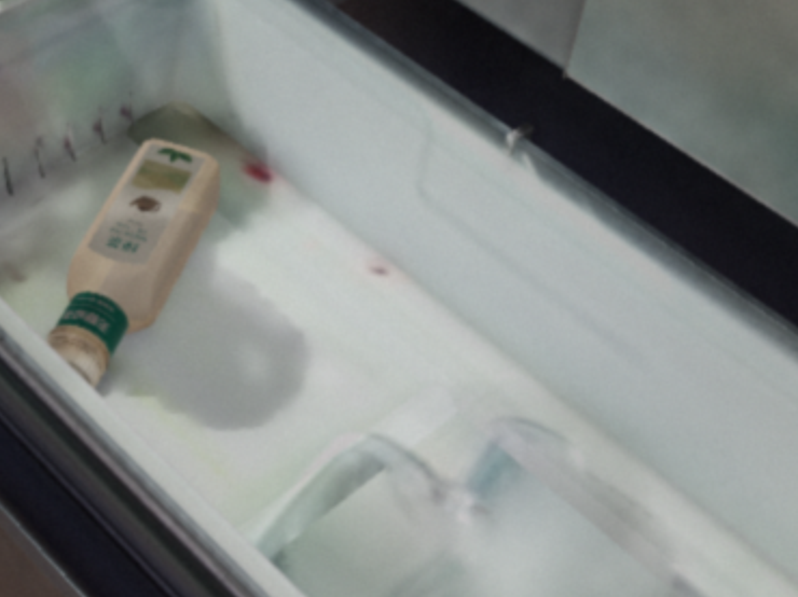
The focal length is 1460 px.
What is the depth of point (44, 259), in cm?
100.0
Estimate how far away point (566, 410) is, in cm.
93.0
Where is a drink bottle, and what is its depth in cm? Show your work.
Location: (111, 253)
Endpoints: (90, 227), (178, 275)
Span in pixels = sqrt((178 - 90)**2 + (275 - 227)**2) = 100 px
True span ~ 6.8 cm
Depth = focal length * true span / span in pixels = 1460 * 6.8 / 100 = 99.3 cm
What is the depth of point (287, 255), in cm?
101.1
